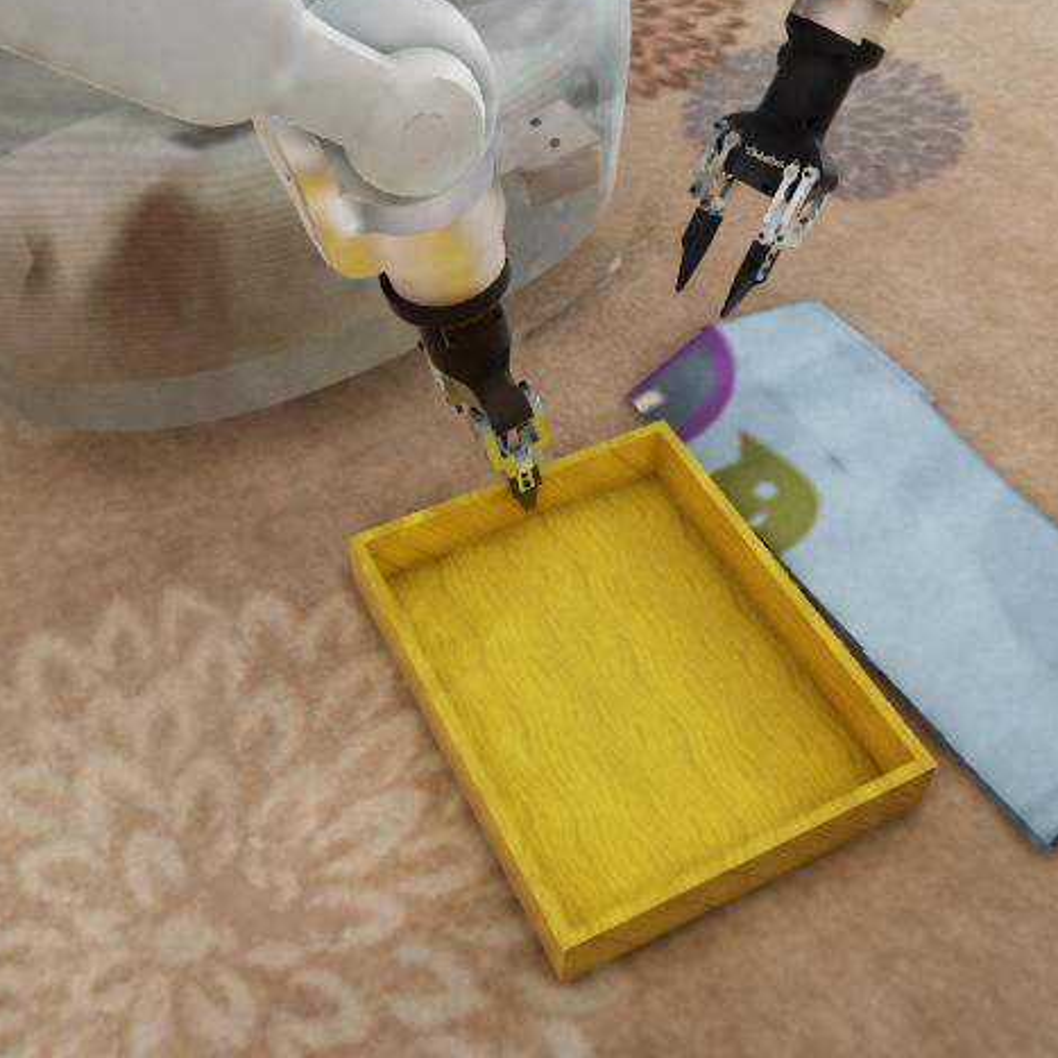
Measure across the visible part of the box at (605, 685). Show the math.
Physical size ≈ 23.0 cm
Opposite edges: (450, 765), (797, 587)
Size in the image = √((797 - 450)² + (765 - 587)²) = 390 px
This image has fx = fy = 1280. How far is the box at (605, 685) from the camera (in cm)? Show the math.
Distance from the camera = focal length × physical size / size in the image = 1280 × 23.0 / 390 = 75.5 cm
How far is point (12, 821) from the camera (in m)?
0.71
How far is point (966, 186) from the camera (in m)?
1.08
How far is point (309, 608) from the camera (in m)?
0.80
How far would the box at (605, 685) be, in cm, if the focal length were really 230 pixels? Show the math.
Distance from the camera = focal length × physical size / size in the image = 230 × 23.0 / 390 = 13.6 cm
